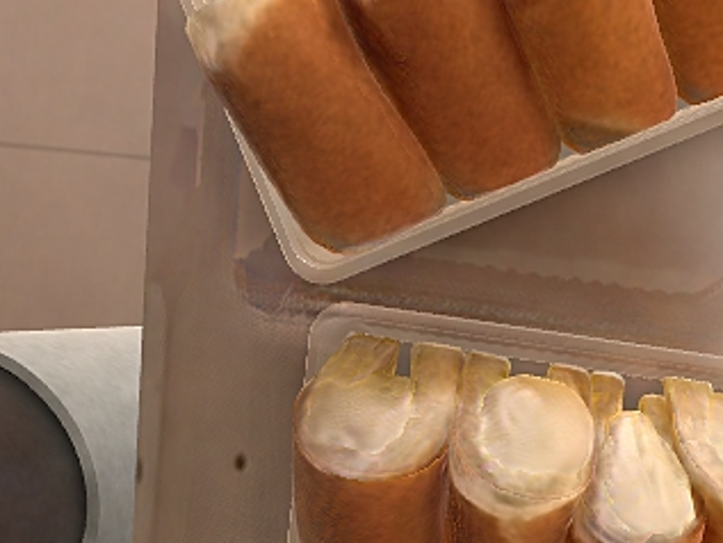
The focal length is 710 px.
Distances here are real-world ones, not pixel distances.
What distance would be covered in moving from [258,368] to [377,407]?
0.257 feet

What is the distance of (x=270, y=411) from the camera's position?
31.8 cm

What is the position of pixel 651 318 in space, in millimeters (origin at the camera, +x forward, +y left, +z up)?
(275, -121, -21)

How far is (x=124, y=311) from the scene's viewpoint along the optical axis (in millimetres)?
1362

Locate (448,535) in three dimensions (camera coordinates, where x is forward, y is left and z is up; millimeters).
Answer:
(257, -35, -103)

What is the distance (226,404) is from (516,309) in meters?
0.133

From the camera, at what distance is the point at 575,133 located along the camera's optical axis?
0.263 metres

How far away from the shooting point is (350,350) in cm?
28.6

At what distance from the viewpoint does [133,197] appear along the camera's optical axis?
1366 millimetres

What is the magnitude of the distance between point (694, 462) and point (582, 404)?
4.5cm

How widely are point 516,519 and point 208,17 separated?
18.5 centimetres

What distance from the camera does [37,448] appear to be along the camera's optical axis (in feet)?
1.316

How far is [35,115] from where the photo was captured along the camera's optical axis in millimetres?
1422

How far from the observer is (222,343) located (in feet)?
1.067

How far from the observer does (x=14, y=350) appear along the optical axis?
17.56 inches

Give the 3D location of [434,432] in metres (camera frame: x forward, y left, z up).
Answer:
(0.247, -0.029, -0.060)
